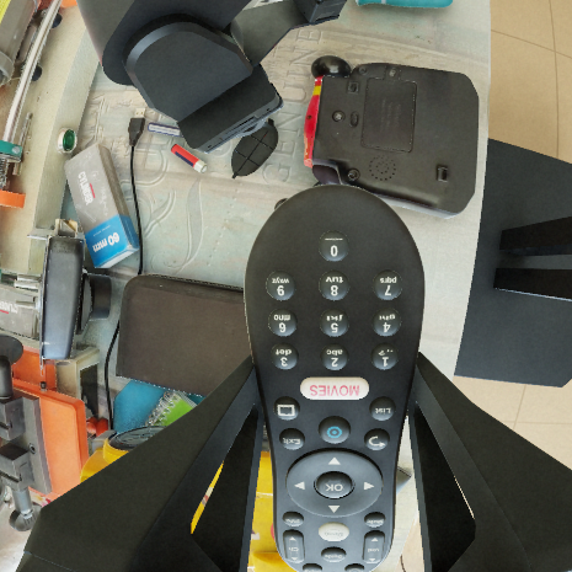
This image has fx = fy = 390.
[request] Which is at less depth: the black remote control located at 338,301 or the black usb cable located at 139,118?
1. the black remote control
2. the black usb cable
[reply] 1
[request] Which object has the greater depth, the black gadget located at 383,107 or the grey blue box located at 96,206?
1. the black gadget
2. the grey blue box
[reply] 2
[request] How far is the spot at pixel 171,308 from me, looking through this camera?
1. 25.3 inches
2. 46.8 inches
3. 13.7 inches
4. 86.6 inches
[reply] 3
